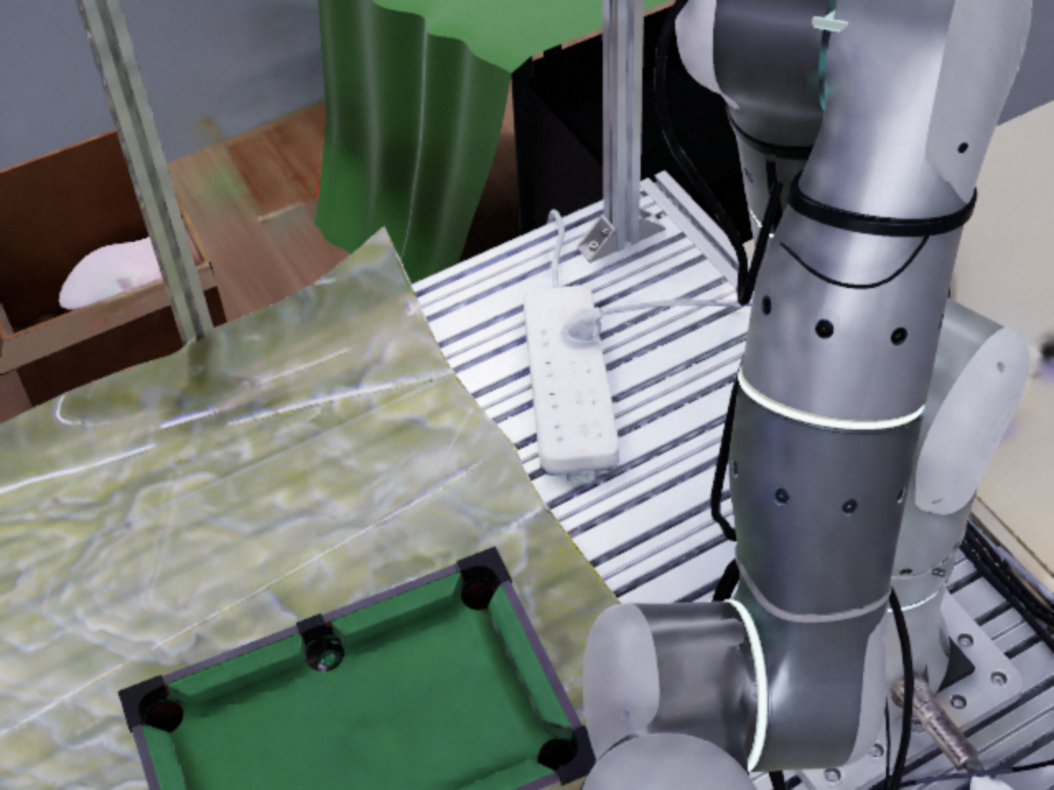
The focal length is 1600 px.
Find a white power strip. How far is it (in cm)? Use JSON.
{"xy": [567, 422], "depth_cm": 159.2}
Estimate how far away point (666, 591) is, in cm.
149.7
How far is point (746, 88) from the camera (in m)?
0.817
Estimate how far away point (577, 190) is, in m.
2.133
